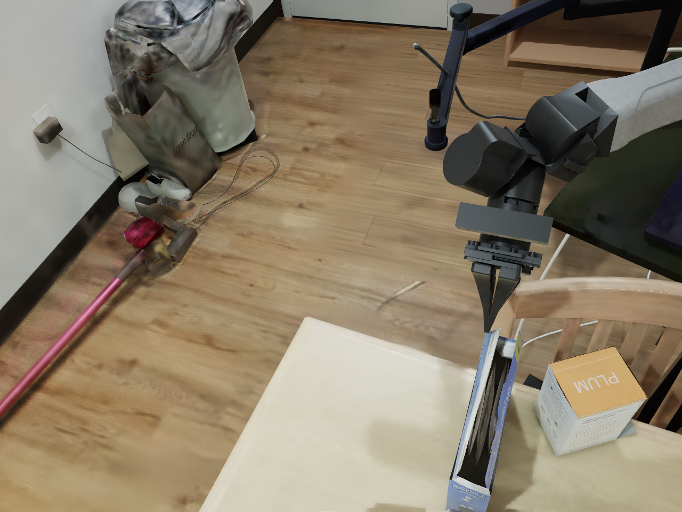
I wonder if the spot at column 598, row 226 is further away from the camera than the packet at column 490, row 387. Yes or no? Yes.
Find the depth of the tea carton at column 590, row 399. Measure in metres. 0.626
How far off is the spot at column 162, row 462 from whoever took this picture, in metres? 1.551
Work out how far the spot at column 463, row 484 is from the camera's viewpoint. Measure in metres. 0.579
hey which is further back, the spot at column 562, row 310 or the spot at column 119, row 397 spot at column 119, row 397
What's the as-the-crow-flies distance from the tea carton at column 590, row 399 to the packet at column 490, row 387, in metres? 0.113
